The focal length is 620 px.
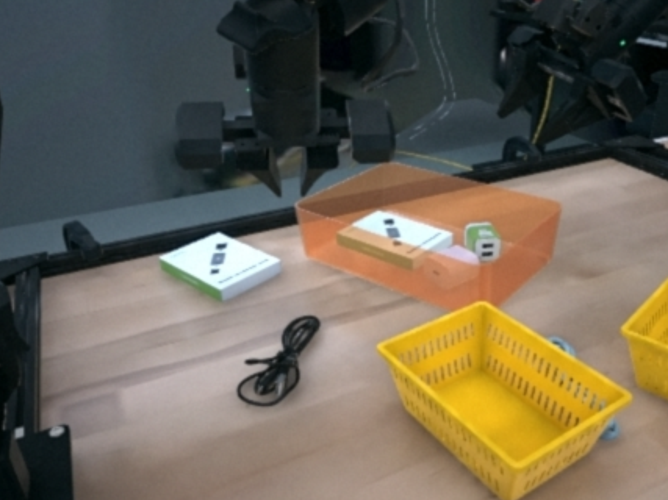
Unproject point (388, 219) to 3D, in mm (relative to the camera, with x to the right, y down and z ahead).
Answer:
(69, -38, 768)

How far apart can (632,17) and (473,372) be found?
0.41 metres

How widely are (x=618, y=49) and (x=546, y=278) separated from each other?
25.5cm

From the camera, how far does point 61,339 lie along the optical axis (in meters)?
0.61

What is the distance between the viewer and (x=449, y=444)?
1.444 feet

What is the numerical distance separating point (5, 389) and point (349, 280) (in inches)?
15.13

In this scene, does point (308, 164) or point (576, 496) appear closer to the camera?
point (576, 496)

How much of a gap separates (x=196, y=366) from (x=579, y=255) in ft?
1.44

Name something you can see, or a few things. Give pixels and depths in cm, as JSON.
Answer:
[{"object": "white flat box", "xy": [196, 266], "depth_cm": 69.3}, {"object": "yellow bin", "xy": [459, 417], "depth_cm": 39.3}, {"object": "black bundled cable", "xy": [290, 350], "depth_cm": 55.3}]

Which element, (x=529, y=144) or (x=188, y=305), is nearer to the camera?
(x=188, y=305)

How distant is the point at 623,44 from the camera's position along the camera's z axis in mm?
626

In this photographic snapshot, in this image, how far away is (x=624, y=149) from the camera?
959 mm

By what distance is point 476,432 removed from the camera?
381mm

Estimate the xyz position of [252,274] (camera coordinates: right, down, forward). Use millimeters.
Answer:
(-86, 26, 670)

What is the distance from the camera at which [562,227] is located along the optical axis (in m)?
0.76

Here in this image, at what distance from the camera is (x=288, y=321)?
2.013 feet

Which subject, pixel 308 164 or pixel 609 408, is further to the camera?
pixel 308 164

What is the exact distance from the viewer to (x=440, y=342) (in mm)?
496
